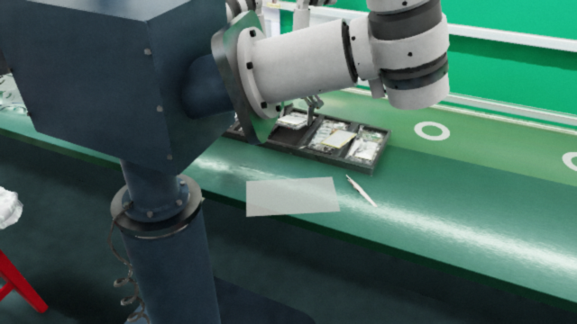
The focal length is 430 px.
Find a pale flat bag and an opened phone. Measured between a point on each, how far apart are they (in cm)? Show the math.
Pale flat bag: at (288, 201), depth ≈ 97.0 cm
Opened phone: at (299, 120), depth ≈ 117.0 cm
Gap in the image plane ≈ 20.5 cm
Depth gap = 117.0 − 97.0 = 20.0 cm
Distance = √(gap in the image plane² + depth gap²) = √(20.5² + 20.0²) = 28.6 cm
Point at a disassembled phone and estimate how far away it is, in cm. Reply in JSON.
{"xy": [316, 144], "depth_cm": 111.6}
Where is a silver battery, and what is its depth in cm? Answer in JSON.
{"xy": [336, 140], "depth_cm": 112.1}
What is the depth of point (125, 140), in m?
0.594
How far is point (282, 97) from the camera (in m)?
0.533
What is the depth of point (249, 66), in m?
0.501
